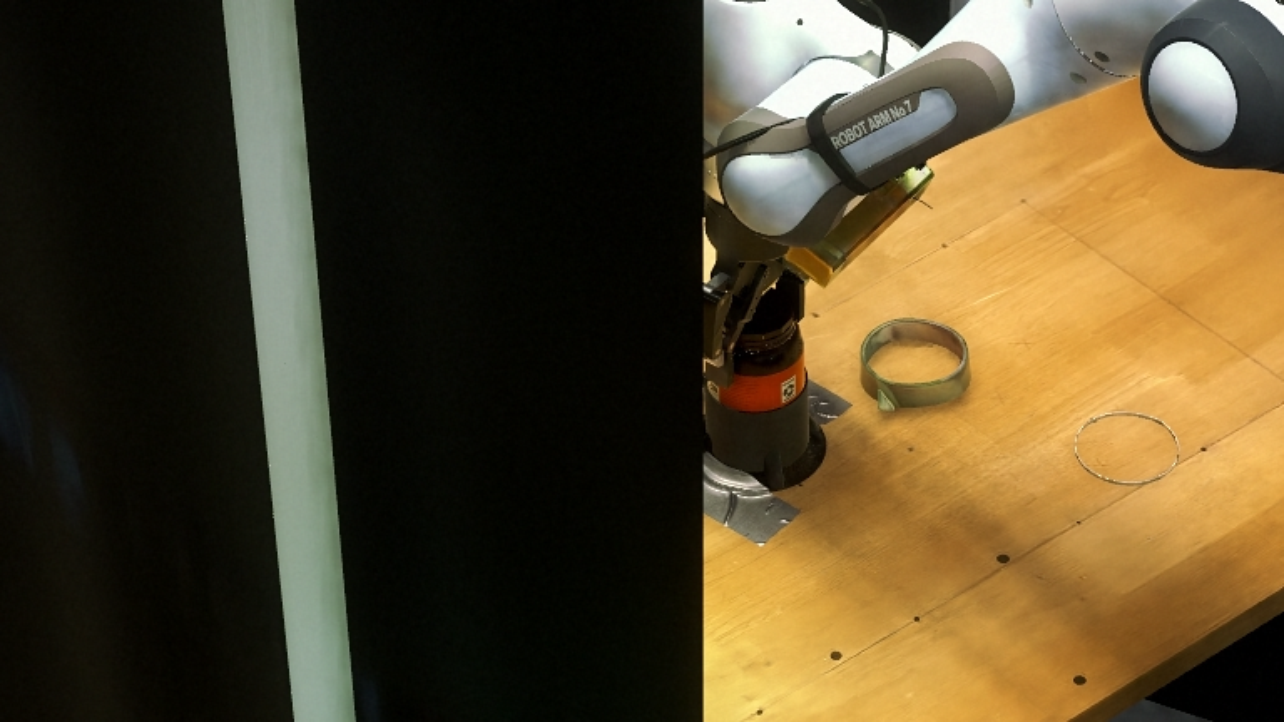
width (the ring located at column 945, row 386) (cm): 8
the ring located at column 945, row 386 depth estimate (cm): 309
